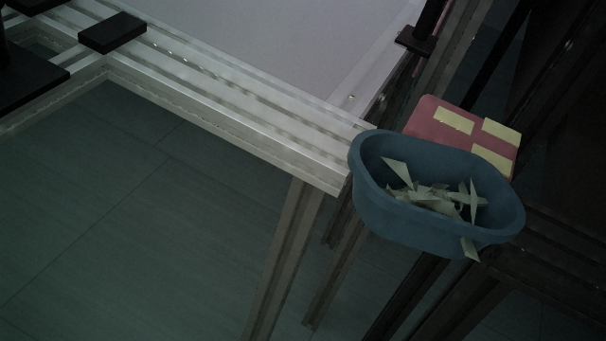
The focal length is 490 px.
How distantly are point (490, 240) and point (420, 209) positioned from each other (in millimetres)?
56

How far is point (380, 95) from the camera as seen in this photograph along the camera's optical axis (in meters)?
0.55

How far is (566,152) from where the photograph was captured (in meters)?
0.55

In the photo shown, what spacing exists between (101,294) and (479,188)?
3.109 ft

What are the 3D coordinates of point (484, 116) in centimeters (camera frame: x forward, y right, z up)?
(202.0, 74.7, 22.4)

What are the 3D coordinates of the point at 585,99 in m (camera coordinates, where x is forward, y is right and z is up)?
(0.651, 0.375, 0.094)

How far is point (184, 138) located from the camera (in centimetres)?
151.1

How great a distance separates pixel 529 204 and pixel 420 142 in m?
0.14

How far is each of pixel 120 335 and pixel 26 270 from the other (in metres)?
0.27

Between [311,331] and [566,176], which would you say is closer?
[566,176]

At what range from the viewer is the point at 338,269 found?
1.01 metres

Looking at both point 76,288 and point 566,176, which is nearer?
point 566,176

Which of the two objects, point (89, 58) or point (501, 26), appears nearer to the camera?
point (89, 58)

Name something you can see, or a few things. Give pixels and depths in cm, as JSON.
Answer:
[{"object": "blue tub", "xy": [401, 197], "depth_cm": 39.1}]

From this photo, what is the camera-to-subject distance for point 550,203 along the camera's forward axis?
513 mm

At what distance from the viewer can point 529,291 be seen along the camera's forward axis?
1.381 feet

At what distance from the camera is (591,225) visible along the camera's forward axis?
46.8 centimetres

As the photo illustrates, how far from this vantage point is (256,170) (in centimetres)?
148.7
